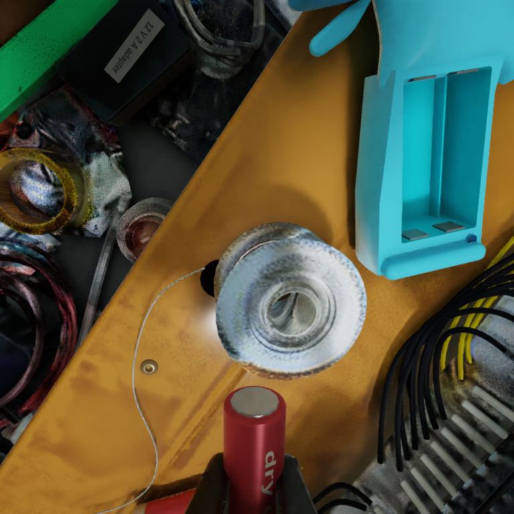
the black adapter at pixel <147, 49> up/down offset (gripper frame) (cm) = 12 up
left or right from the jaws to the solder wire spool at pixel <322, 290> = right
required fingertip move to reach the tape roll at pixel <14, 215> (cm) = 16 left, 2 up, 16 forward
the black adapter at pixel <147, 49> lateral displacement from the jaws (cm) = 7 left
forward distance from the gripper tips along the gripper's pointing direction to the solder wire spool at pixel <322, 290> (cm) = 5
